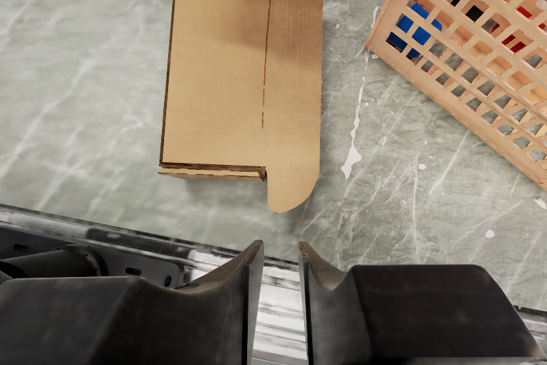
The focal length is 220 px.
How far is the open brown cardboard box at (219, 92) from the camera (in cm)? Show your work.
Physical span ≈ 14.4 cm
Endpoints: (165, 88), (321, 101)
Span in pixels = √((321 − 165)² + (101 − 88)²) = 157 px
Depth = focal length × physical span ÷ span in pixels = 220 × 14.4 ÷ 157 = 20.2 cm
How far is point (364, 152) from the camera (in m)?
0.254
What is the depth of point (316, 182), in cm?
25.0
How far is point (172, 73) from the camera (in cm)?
20.2
